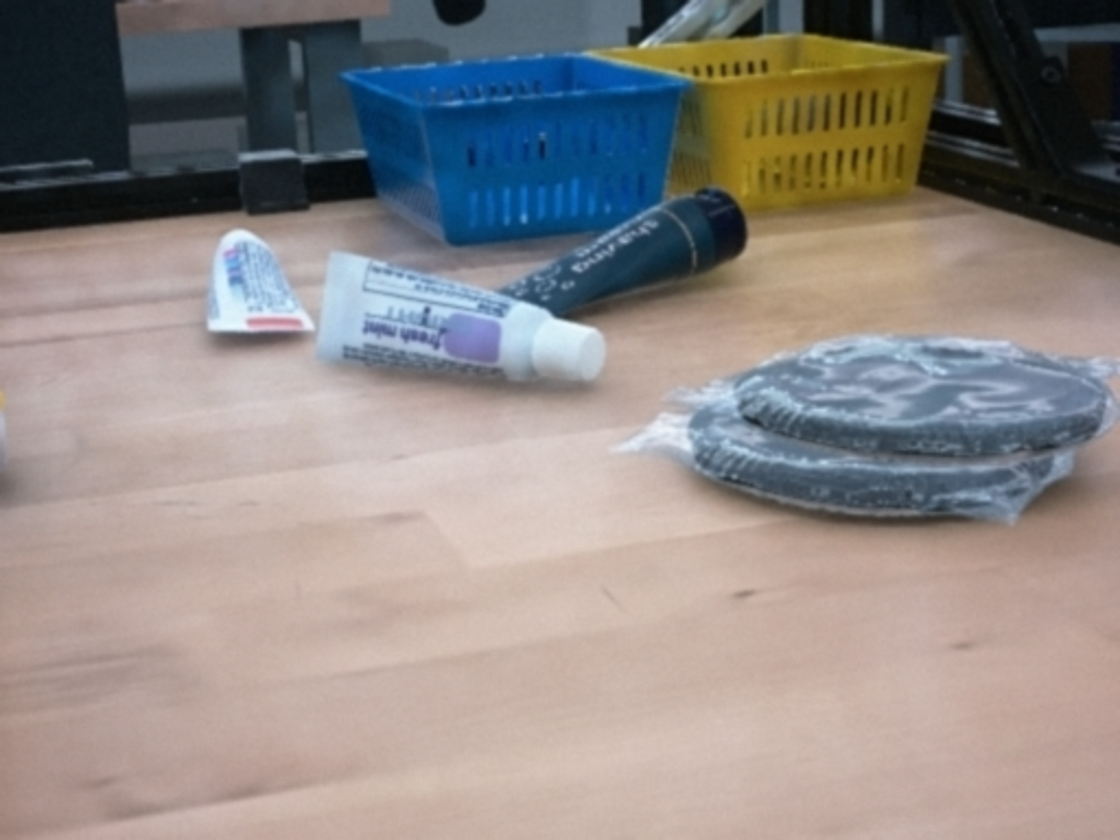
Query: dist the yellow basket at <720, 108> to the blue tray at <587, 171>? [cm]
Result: 6.1 cm
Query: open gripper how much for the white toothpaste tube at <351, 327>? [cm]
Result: 2.7 cm
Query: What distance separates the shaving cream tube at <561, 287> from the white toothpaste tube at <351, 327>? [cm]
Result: 8.8 cm
